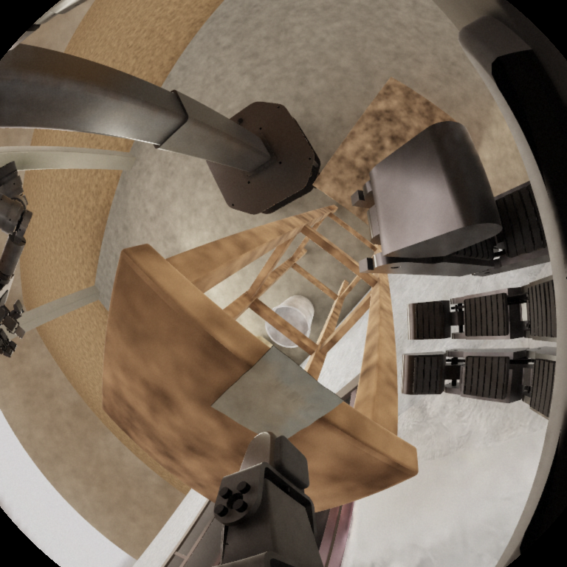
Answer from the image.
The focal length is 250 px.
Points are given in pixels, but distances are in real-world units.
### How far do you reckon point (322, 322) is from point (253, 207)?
92.4 cm.

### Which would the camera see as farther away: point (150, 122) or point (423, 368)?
Point (150, 122).

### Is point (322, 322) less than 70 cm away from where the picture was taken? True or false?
False.

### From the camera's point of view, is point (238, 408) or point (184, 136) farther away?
Point (184, 136).

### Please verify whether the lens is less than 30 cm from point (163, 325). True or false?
True.

